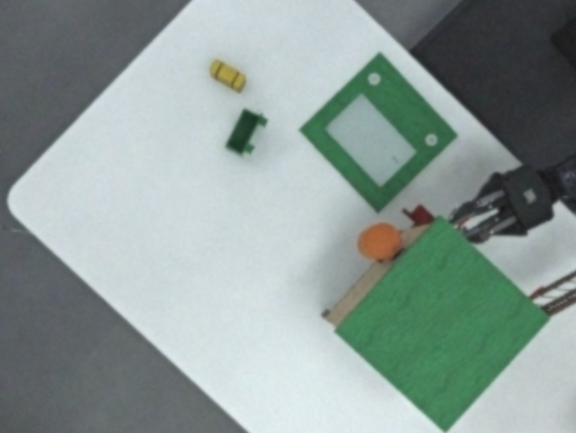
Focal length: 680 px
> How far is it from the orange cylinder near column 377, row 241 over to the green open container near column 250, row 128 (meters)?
0.298 metres
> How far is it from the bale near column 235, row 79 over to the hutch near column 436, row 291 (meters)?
0.431 metres
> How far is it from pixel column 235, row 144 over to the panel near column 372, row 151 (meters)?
0.208 metres
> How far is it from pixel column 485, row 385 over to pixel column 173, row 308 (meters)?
0.465 metres
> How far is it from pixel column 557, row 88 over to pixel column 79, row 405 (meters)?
1.445 metres
